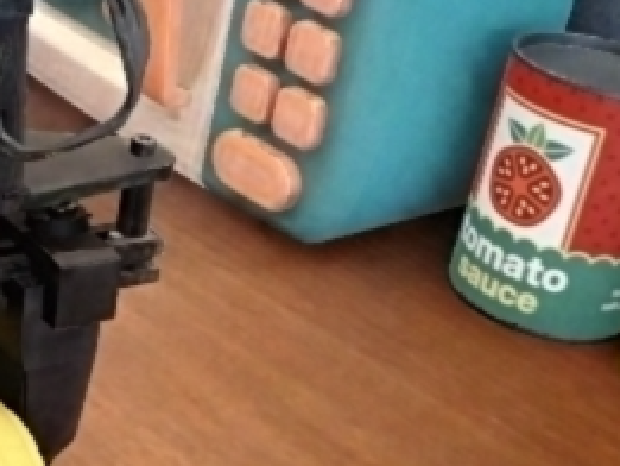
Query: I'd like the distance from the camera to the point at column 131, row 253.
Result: About 25.2 centimeters.
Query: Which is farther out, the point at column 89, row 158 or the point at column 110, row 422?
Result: The point at column 110, row 422.
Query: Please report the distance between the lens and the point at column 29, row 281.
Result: About 23.5 centimeters.
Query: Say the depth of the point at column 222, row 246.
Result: About 43.1 centimeters.
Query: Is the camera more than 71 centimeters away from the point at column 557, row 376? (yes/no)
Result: No.
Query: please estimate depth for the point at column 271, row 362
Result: About 37.0 centimeters.
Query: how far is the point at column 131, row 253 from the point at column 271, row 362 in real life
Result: About 12.5 centimeters.
